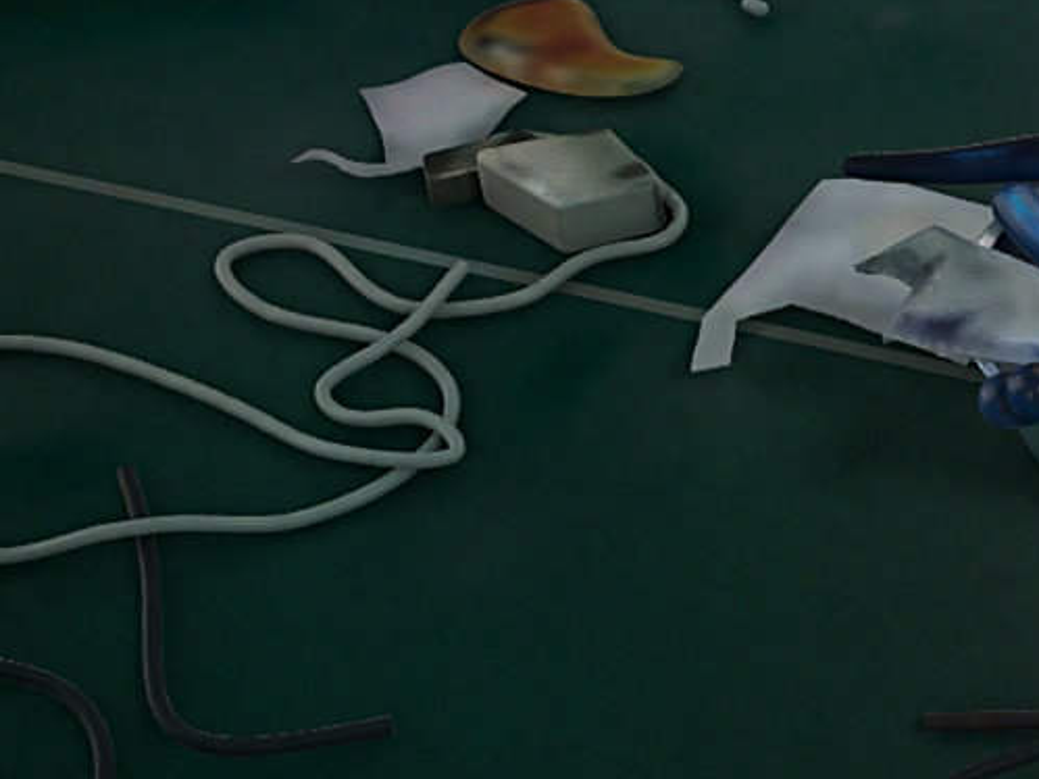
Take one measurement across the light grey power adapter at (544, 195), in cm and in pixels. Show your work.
Physical span: about 3.7 cm
Edges: (544, 137), (544, 239)
Span in pixels = 239 - 137 = 102 px
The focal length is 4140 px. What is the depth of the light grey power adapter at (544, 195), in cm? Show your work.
Depth = focal length * physical span / span in pixels = 4140 * 3.7 / 102 = 150.2 cm
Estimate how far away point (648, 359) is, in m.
1.416
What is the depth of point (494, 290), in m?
1.449
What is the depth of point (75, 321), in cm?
146.1
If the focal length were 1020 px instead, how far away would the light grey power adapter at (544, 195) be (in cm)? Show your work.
Depth = focal length * physical span / span in pixels = 1020 * 3.7 / 102 = 37.0 cm
